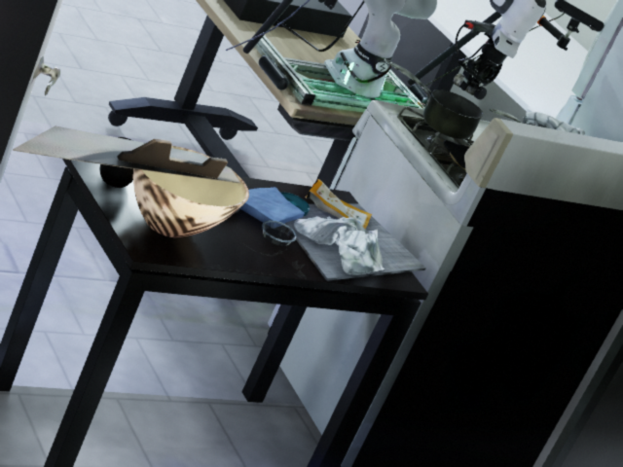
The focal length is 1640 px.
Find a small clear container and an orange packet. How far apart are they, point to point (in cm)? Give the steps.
Small clear container: pixel (274, 235), depth ≈ 429.3 cm
Orange packet: pixel (326, 204), depth ≈ 450.2 cm
Difference across the image ≈ 16.4 cm
Depth difference = 450.2 − 429.3 = 20.9 cm
Total distance = √(difference across the image² + depth difference²) = √(16.4² + 20.9²) = 26.6 cm
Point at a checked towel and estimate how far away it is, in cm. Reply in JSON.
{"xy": [352, 251], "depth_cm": 427.3}
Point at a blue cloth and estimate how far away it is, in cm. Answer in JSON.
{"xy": [260, 198], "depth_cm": 439.1}
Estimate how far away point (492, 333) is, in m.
4.76
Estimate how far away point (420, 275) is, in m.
4.60
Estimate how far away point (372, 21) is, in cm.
522.4
